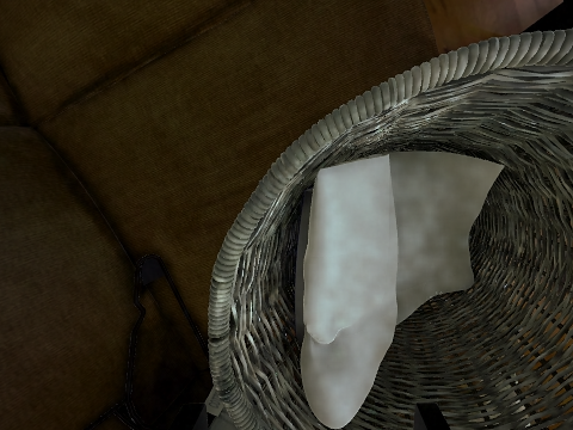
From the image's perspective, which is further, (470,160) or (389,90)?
(470,160)

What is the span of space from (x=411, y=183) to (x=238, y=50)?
1.060 feet

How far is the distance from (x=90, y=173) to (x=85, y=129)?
0.244 feet

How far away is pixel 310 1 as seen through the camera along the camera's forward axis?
13.76 inches

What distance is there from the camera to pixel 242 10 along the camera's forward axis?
1.244 feet

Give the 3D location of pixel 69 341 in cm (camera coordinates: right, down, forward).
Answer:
(-28.8, 17.0, 38.3)

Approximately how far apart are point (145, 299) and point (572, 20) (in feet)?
2.004

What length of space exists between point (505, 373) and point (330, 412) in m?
0.167

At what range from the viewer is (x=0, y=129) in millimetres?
458

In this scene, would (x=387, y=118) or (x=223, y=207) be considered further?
(x=223, y=207)

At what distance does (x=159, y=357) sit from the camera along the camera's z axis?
0.459 m

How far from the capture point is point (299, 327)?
0.199 m

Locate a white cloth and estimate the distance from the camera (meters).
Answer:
(427,215), 0.221 meters

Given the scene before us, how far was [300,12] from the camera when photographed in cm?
35.4

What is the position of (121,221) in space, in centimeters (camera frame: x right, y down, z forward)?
(-28.2, 1.1, 48.3)

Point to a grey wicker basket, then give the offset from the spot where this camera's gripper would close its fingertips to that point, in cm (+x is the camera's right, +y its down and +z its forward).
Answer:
(473,115), offset (10.6, -13.2, 4.9)

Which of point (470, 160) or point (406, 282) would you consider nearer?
point (470, 160)

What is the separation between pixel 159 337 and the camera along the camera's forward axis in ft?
1.535

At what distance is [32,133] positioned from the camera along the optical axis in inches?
19.25

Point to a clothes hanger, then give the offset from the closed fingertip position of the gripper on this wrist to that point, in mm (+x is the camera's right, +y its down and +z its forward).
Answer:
(153, 271), offset (-229, 25, 368)
